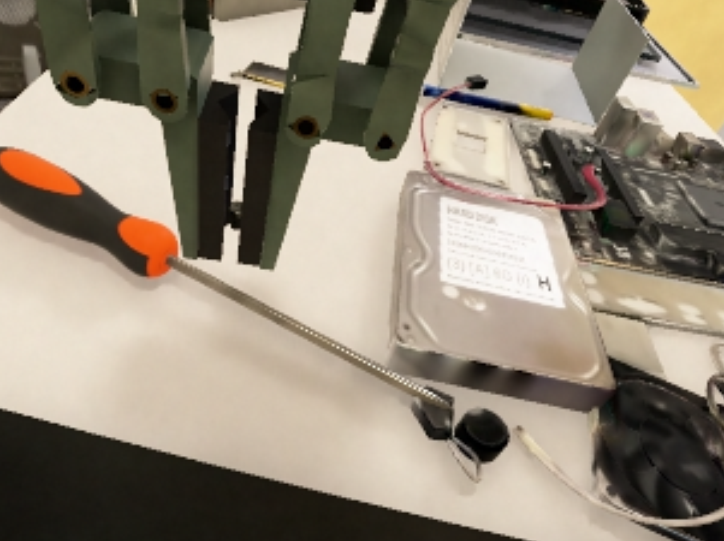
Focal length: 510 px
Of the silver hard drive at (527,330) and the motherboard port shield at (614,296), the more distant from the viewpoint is the motherboard port shield.
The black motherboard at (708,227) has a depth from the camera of 15.3 inches.
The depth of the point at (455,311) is 9.7 inches.
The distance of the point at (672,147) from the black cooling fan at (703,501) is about 13.7 inches.
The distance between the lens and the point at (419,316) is 9.4 inches.
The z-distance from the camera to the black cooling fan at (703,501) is 8.6 inches.
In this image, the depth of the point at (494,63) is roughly 21.7 inches.
